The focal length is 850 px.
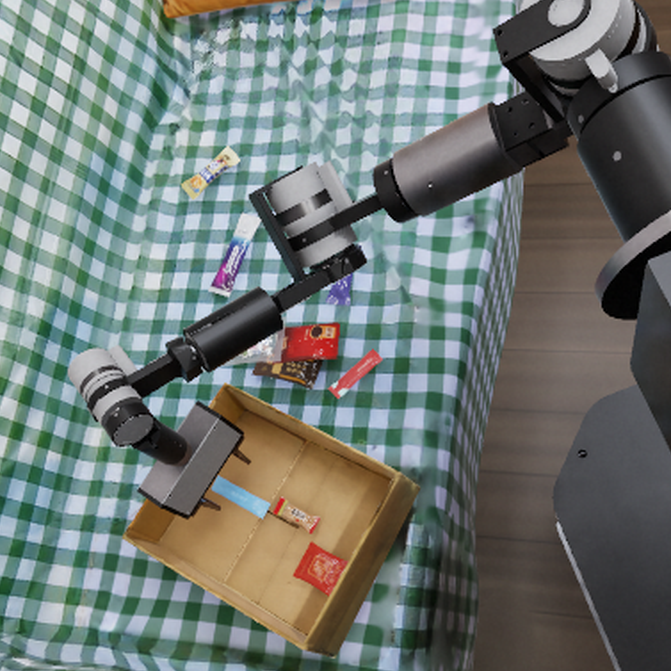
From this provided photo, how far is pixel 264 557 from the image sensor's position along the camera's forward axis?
1258mm

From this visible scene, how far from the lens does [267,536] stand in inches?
50.01

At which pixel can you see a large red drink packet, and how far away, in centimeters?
(314,335), 137.9 centimeters

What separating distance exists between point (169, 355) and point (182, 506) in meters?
0.229

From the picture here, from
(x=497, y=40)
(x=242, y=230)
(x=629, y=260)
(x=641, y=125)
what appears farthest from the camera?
(x=242, y=230)

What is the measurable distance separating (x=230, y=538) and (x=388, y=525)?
252 mm

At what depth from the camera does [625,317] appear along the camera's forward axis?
822 mm

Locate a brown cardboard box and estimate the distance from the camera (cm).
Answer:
(342,501), 125.6 cm

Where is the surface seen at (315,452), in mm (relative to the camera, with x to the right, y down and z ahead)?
(-30, 180, 1297)

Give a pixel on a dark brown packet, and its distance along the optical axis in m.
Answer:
(308, 378), 1.361 m

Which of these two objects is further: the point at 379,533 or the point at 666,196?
the point at 379,533

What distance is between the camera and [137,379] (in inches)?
39.65

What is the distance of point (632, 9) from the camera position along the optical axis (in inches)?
31.49

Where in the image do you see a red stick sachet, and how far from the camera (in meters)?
(346, 379), 1.349 meters

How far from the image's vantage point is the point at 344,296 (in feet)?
4.583

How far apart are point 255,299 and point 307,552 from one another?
0.409m

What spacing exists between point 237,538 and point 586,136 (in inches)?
30.62

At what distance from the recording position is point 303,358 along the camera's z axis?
136.3cm

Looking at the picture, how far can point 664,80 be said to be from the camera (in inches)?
30.33

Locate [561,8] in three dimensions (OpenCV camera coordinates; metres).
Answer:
(0.208, -0.302, 0.800)

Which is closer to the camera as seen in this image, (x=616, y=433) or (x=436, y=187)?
(x=436, y=187)
